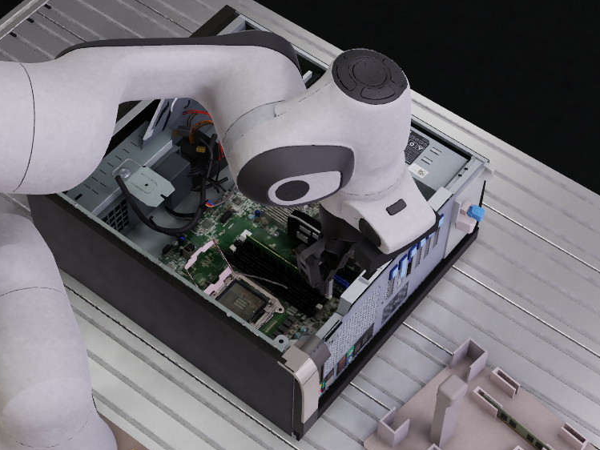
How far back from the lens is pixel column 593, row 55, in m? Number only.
3.13

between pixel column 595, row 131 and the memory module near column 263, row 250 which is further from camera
pixel column 595, row 131

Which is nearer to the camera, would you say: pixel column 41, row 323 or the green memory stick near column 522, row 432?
pixel column 41, row 323

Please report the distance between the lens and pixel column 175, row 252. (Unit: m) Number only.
1.81

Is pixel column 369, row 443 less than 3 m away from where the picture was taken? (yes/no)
yes

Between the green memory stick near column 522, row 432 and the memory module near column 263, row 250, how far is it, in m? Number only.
0.42

